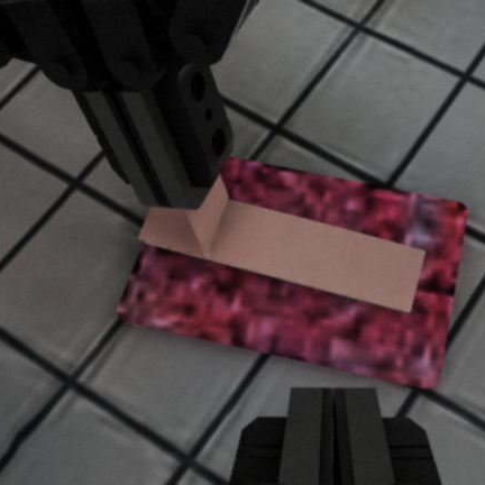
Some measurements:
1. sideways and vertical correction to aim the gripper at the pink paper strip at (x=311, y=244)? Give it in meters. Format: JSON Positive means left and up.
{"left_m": 0.004, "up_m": 0.010}
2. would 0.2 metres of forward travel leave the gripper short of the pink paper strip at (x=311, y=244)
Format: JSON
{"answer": false}
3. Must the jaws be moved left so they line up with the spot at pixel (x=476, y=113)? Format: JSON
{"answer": false}
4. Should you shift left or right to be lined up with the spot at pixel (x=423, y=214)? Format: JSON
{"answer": "right"}
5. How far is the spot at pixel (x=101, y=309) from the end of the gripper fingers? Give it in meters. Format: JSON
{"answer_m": 0.122}
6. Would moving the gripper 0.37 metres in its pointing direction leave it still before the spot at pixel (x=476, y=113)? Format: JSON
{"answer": false}
